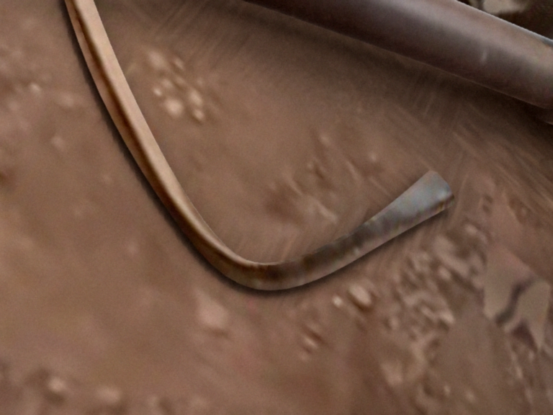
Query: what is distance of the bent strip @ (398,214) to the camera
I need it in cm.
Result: Approx. 30 cm.
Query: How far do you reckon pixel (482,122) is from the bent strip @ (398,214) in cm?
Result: Approx. 8 cm.
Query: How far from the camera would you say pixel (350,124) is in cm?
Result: Approx. 32 cm.
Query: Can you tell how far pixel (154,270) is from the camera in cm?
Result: Approx. 25 cm.
